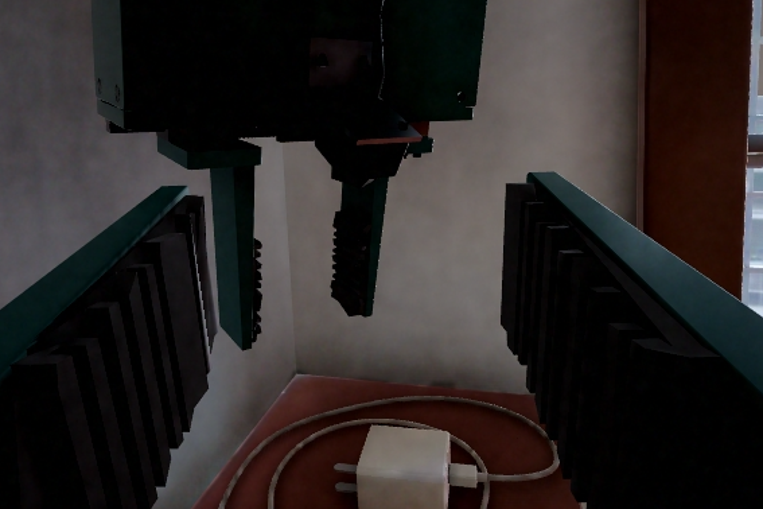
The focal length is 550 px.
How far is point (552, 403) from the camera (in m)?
0.06
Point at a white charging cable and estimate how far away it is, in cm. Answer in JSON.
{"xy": [342, 410], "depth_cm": 43.1}
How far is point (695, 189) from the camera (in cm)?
36.8
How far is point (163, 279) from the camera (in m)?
0.06
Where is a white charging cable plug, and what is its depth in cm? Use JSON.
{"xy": [459, 473], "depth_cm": 32.8}
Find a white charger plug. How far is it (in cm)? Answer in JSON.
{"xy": [390, 473], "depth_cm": 31.7}
